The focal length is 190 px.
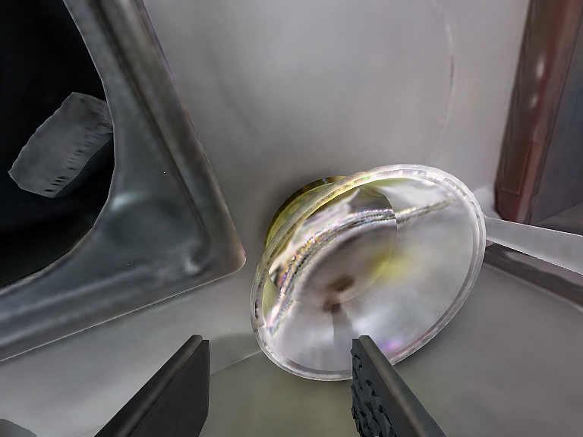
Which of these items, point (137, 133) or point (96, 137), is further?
point (96, 137)

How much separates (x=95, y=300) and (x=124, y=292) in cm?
1.5

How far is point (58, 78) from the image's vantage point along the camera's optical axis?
15.9 cm

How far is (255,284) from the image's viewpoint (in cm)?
6.4

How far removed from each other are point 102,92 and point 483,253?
0.305m

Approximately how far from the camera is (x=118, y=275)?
0.342 ft

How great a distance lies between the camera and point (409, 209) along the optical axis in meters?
0.106

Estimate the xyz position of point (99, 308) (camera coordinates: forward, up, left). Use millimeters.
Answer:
(97, -47, 99)

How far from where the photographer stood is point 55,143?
145 millimetres

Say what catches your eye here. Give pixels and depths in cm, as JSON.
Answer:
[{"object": "tapered tub", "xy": [387, 257], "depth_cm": 12.3}]

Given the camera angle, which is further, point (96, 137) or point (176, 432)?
point (96, 137)

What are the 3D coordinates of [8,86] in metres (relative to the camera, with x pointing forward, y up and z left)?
(0.154, 0.110, 0.234)

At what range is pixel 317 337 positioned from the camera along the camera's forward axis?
0.369 ft

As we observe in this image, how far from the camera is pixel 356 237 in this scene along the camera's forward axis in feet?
0.384

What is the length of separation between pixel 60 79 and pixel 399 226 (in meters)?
0.300

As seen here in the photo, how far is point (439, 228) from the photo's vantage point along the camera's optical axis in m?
0.100

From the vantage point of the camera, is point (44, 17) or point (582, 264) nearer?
point (582, 264)

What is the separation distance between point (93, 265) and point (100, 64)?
0.318 ft
